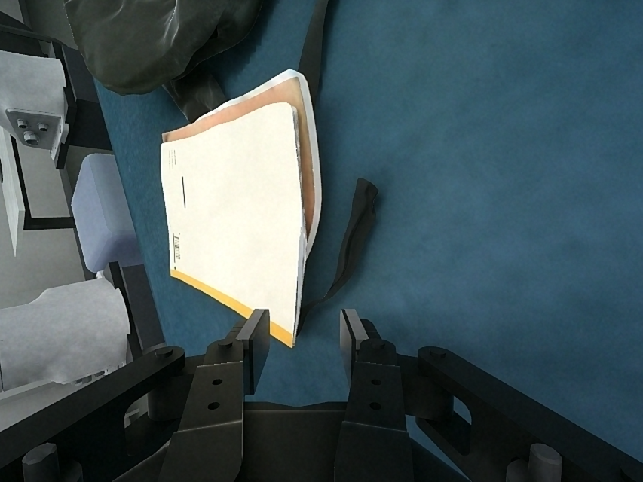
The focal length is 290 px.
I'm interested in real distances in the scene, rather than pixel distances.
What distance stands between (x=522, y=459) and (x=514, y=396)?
0.045 feet

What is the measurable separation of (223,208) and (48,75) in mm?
616

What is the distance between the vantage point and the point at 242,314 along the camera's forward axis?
0.727 feet

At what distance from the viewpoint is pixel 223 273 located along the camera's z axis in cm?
24.2

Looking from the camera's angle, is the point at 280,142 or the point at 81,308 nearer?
the point at 280,142

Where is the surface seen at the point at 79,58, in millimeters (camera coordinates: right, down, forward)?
(-509, -383, 594)

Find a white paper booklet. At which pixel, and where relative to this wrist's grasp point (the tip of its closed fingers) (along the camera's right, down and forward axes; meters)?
(246, 157), offset (-0.043, -0.101, 0.056)

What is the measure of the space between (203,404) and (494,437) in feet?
0.225

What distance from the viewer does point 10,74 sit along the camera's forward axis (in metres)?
0.506

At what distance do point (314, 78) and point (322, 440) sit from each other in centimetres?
19.4

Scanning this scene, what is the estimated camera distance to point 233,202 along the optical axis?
0.714ft

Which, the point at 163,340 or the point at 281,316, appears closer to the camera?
the point at 281,316

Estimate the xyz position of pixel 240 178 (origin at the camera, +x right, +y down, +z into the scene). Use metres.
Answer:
(-0.058, -0.044, 0.205)

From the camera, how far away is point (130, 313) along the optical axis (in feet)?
1.509

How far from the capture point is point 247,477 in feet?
0.171

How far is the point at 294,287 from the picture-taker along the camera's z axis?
178mm

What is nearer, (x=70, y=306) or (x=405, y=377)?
(x=405, y=377)

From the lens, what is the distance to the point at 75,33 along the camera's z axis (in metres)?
0.279
